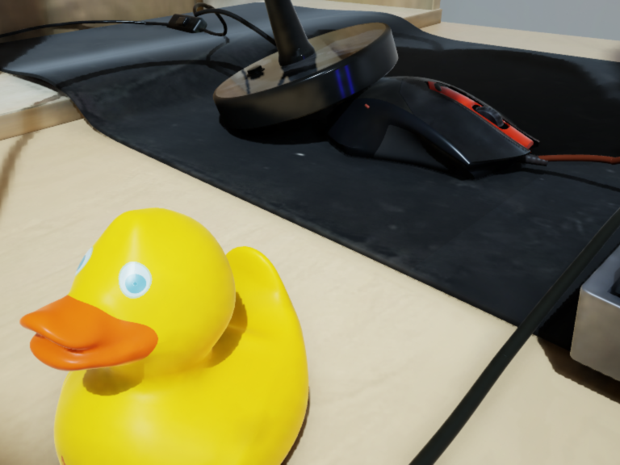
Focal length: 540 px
How much distance separates the camera from the cable at (609, 161)?
Answer:
roughly 26.2 cm
So how far away from us is the inline cord switch at (189, 21) in this picture?
Answer:
roughly 56.8 cm
Work out how far the spot at (465, 84) is from the camera's viewpoint.
Answer:
roughly 44.1 cm
Would you say the yellow rubber duck at (225, 374) or the spot at (36, 243) is farther from the camera?
Answer:
the spot at (36, 243)
Estimate the distance from the camera to the black gooseneck desk lamp at (299, 83).
Answer:
roughly 29.6 cm
